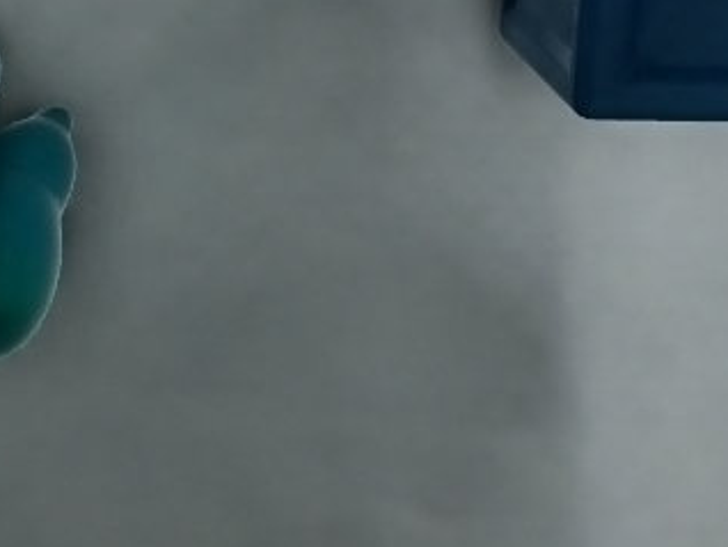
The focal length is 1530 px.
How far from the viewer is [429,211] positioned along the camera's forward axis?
0.762 feet

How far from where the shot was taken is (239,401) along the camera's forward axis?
240mm

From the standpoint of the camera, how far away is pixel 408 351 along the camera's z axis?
23.9 cm

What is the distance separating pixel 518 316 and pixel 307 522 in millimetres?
48

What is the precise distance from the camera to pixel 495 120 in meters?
0.23

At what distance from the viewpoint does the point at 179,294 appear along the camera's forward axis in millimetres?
233

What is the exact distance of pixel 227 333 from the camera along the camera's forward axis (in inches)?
9.29

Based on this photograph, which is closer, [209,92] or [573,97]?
[573,97]

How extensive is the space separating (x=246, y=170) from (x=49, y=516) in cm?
6.6

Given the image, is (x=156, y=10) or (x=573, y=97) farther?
(x=156, y=10)

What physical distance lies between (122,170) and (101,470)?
5.0cm

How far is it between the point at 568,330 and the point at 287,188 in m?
0.05

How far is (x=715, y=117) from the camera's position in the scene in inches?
6.89

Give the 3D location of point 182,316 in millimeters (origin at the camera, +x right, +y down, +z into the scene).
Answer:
(-28, 7, 235)

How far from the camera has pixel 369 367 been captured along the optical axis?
24.0cm

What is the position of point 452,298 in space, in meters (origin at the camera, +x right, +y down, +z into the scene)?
(0.013, 0.004, 0.237)

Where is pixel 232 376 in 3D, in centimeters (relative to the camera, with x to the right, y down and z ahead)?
(-2.1, 1.6, 23.8)

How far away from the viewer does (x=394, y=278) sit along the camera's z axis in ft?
0.77

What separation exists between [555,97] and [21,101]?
0.08 metres

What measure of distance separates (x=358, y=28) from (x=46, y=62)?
45 millimetres
